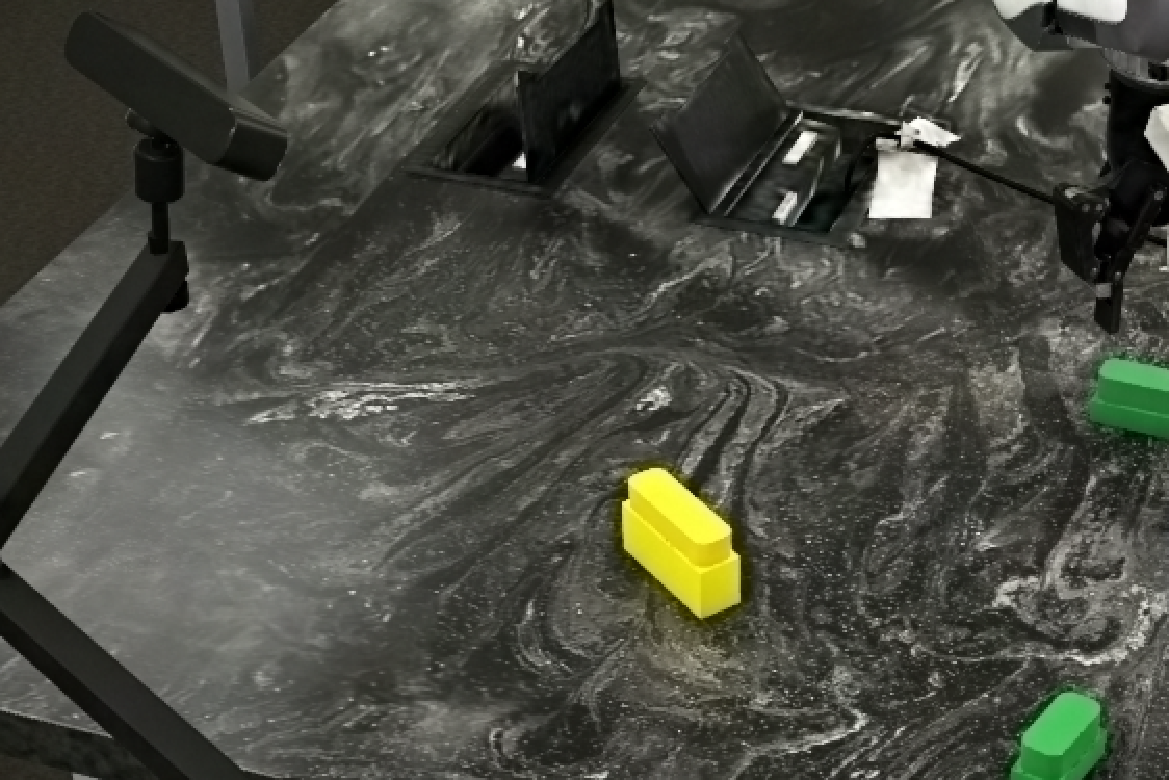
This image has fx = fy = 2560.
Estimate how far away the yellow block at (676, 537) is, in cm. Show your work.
True span: about 10.3 cm
Endpoints: (628, 493), (740, 596)
Span in pixels = sqrt((740 - 628)^2 + (596 - 493)^2) = 152 px
Distance from the camera = focal length * true span / span in pixels = 2560 * 10.3 / 152 = 173.5 cm
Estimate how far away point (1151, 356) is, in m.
1.917
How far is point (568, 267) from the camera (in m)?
2.035
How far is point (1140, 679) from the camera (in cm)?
161.6
